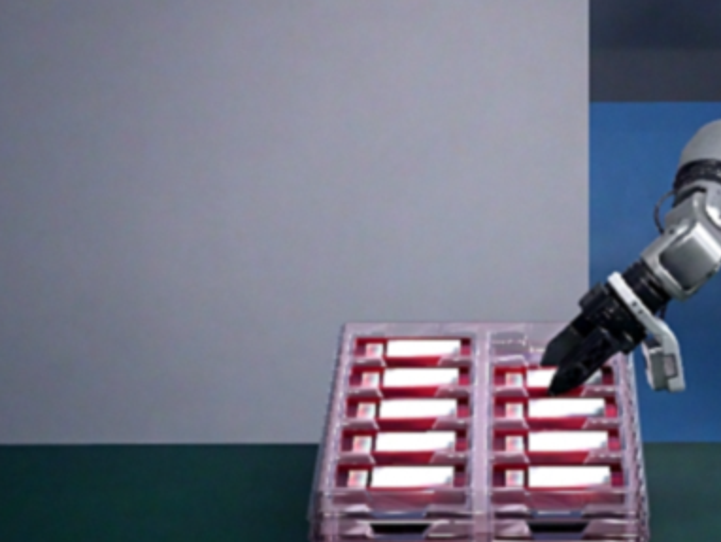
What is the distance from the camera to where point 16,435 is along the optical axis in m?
4.190

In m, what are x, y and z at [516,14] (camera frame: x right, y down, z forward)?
(0.193, -0.319, 4.019)

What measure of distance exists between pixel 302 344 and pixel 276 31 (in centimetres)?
41.2

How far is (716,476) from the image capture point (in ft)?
10.206

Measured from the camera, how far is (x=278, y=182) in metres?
4.086

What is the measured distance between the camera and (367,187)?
408.7 cm

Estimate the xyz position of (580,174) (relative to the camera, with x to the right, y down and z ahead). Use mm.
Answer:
(277, -121, 4079)

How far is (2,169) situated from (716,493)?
4.361 feet

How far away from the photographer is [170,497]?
121.51 inches

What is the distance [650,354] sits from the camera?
2985 millimetres

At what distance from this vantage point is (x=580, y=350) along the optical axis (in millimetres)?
2961

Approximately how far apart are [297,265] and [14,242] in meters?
0.360

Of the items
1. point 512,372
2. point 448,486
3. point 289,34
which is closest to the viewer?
point 448,486

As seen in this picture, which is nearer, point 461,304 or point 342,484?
point 342,484

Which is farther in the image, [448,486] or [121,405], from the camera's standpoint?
[121,405]

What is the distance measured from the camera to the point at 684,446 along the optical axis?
3.192 metres

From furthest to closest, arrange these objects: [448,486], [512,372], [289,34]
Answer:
[289,34] → [512,372] → [448,486]

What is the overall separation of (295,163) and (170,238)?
0.614 ft

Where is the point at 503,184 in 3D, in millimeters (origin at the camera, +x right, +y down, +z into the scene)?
(180, -109, 4084)

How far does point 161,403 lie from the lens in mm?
4175

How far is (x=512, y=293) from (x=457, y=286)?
70mm

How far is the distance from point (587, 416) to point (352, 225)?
1230 mm

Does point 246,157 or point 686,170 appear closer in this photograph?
point 686,170
